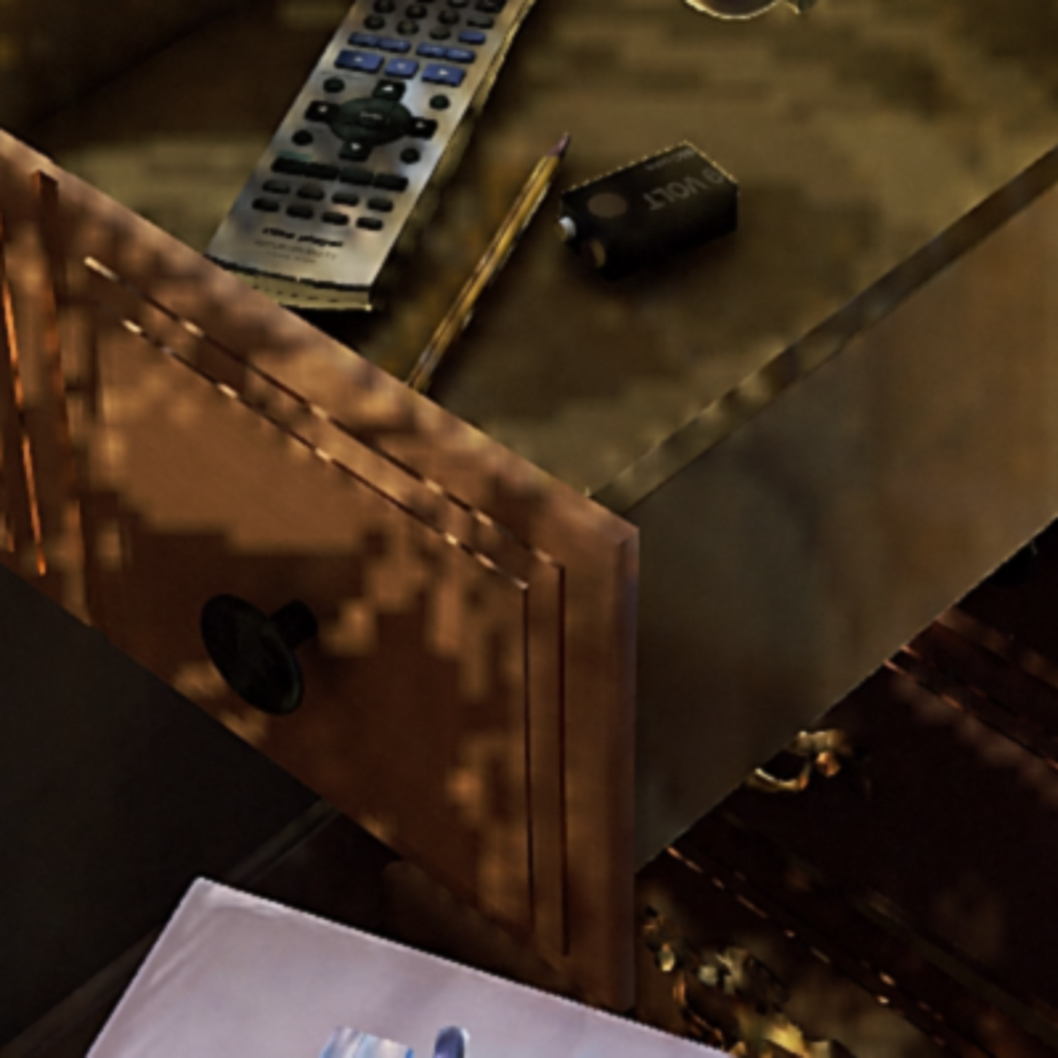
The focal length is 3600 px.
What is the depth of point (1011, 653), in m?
1.136
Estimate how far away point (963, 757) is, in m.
1.162
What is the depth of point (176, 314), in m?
0.818
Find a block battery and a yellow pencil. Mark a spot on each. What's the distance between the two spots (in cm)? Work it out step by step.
Block battery: pixel (661, 213), depth ≈ 99.7 cm
Yellow pencil: pixel (481, 287), depth ≈ 99.3 cm
Gap in the image plane ≈ 5.4 cm
Depth gap = 99.7 - 99.3 = 0.4 cm
Total distance = √(gap in the image plane² + depth gap²) = √(5.4² + 0.4²) = 5.4 cm
